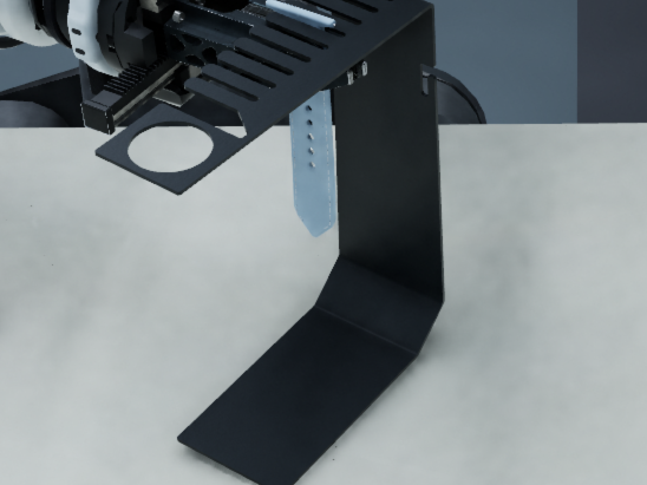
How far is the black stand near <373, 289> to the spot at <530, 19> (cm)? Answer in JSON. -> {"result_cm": 167.3}
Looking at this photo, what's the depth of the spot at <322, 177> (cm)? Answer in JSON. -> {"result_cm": 84.7}
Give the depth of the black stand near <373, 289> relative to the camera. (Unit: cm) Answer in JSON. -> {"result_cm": 93.1}
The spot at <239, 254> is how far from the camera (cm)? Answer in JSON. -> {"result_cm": 98.8}
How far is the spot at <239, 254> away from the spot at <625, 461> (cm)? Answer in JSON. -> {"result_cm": 22.0}
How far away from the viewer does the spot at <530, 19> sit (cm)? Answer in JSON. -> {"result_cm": 256.5}
